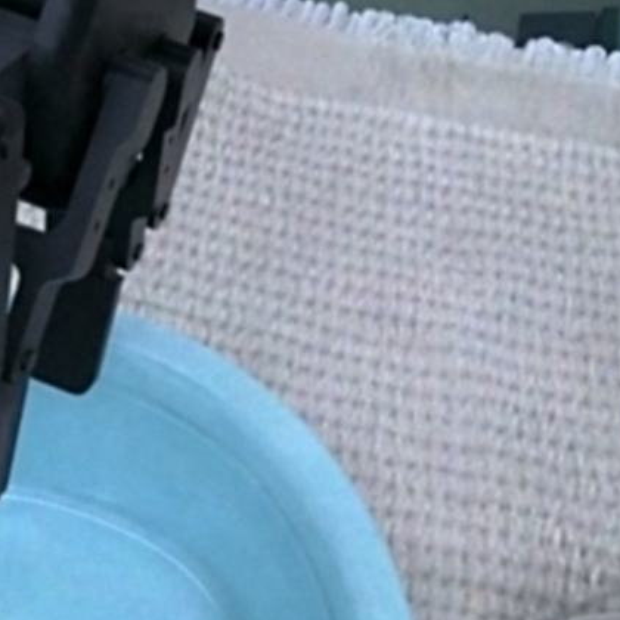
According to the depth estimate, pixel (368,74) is 49.9 cm from the camera.
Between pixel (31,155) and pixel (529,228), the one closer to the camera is pixel (31,155).
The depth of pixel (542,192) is 47.8 cm.
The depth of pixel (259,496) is 31.0 cm.
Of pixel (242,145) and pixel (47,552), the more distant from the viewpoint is pixel (242,145).
